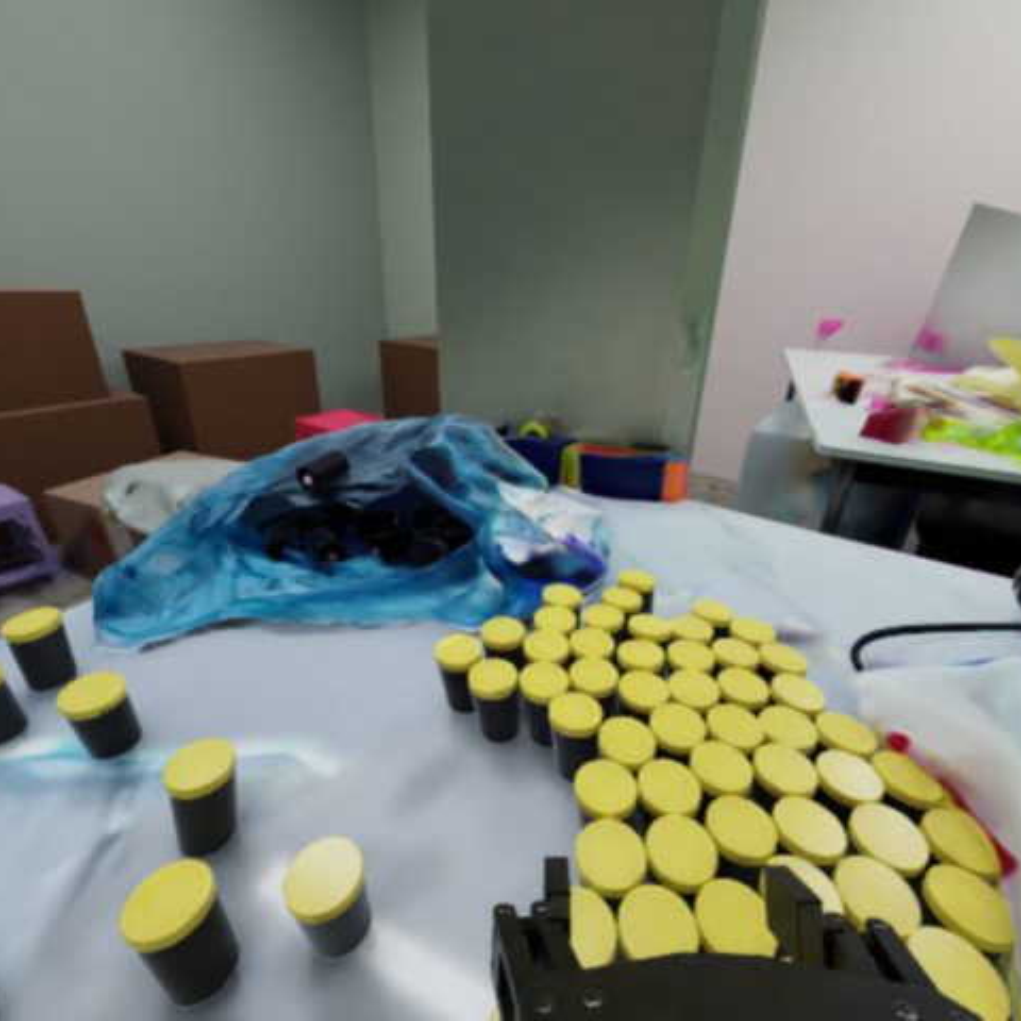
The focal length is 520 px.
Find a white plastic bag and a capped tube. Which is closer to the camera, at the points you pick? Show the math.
White plastic bag: at (1000, 756), depth ≈ 25.9 cm
Capped tube: at (311, 888), depth ≈ 21.8 cm
Depths: 21.8 < 25.9
Answer: capped tube
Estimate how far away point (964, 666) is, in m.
0.324
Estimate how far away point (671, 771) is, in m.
0.277
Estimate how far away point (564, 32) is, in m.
0.645
